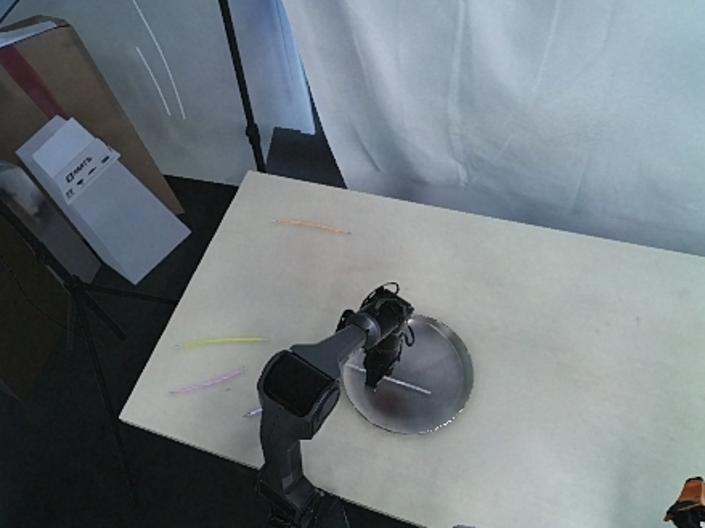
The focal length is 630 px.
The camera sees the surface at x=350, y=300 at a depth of 1.4 metres.
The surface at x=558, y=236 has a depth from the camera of 1.4 metres.
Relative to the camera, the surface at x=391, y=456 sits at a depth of 1.2 metres.
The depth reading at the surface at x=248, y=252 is 1.5 metres.
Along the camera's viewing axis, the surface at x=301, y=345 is 0.9 metres out.
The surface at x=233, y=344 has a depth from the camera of 1.4 metres.
